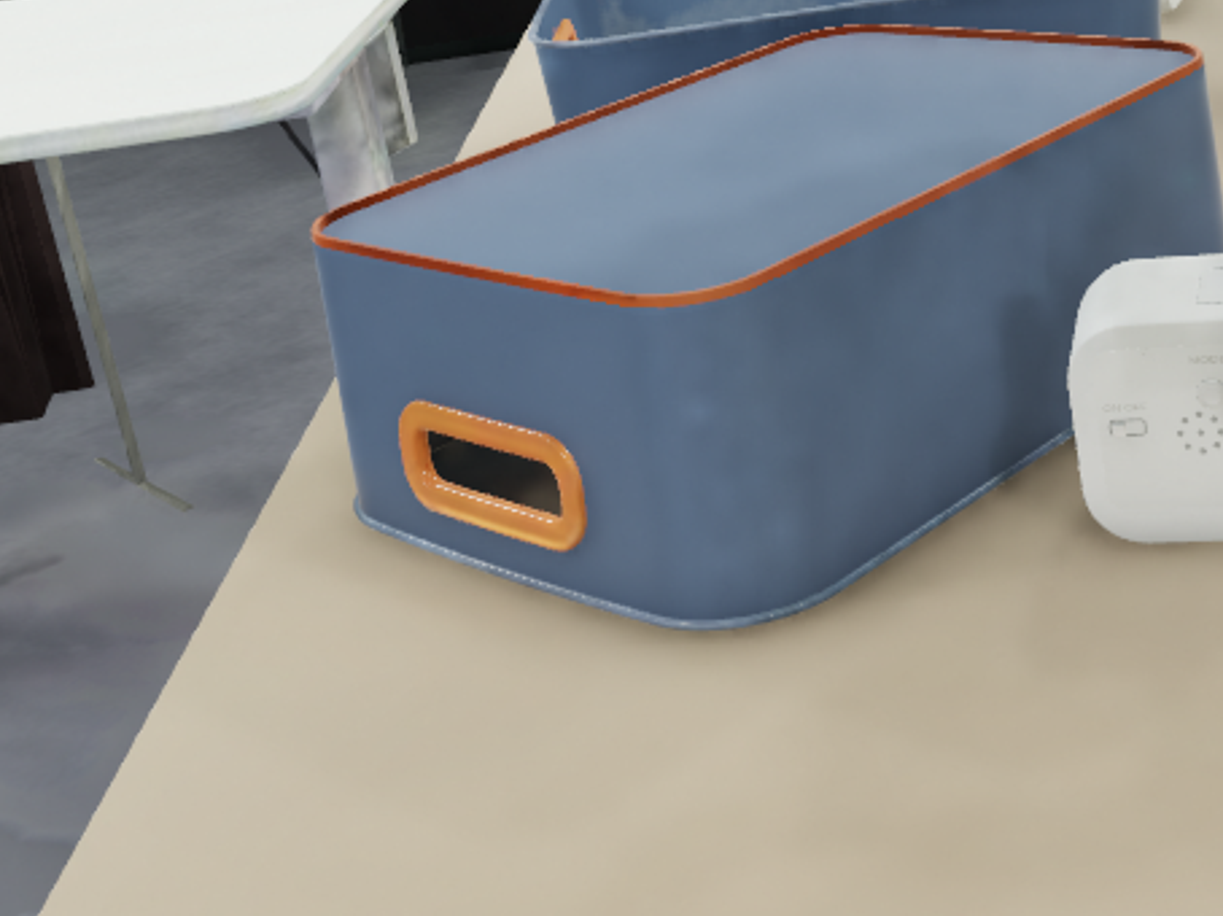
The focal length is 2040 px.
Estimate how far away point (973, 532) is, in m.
0.584
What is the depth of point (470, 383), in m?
0.584
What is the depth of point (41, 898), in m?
2.048
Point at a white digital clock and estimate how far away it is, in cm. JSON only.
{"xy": [1154, 462], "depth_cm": 55.3}
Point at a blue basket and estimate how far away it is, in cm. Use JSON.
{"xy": [696, 330], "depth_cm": 52.6}
